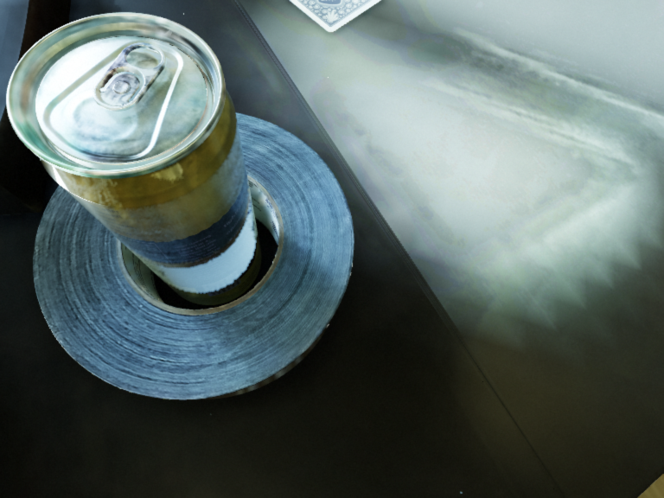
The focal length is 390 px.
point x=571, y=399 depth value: 0.231 metres
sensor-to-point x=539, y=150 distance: 0.296 metres
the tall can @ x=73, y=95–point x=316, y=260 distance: 0.119 metres
